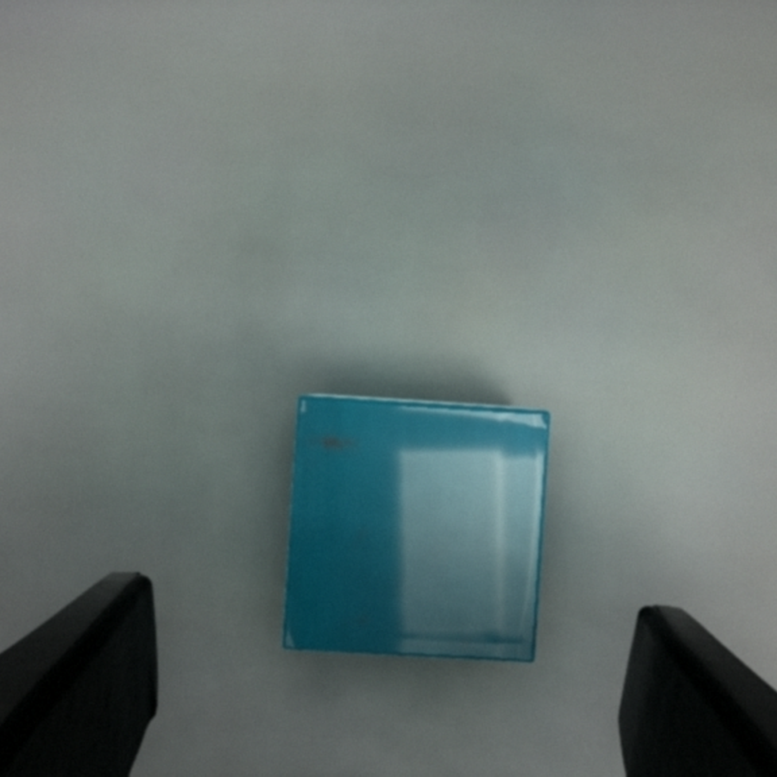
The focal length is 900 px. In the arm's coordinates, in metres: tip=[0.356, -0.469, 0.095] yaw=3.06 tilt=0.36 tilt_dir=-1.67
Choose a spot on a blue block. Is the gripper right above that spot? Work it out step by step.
Blue block: at (463, 505)
Going straight down, the gripper lands at: (395, 617)
Gap right in the picture ≈ 0.010 m
Gap up in the picture ≈ 0.018 m
Picture right, in the arm's axes = (cos(yaw), sin(yaw)) = (cos(3.06), sin(3.06)) = (-0.997, 0.082)
Picture up, in the arm's axes = (-sin(yaw), cos(yaw)) = (-0.082, -0.997)
Move = gap right × picture right + gap up × picture up = 0.010 × (-0.997, 0.082) + 0.018 × (-0.082, -0.997) = (-0.011, -0.017) m
Target = tip + move = (0.356, -0.469) + (-0.011, -0.017) = (0.345, -0.486) m
Distance to move = √((-0.011)² + (-0.017)²) = 0.02025 m
Lined up (within 0.02 m)? 0.02025 ≥ 0.02, so no
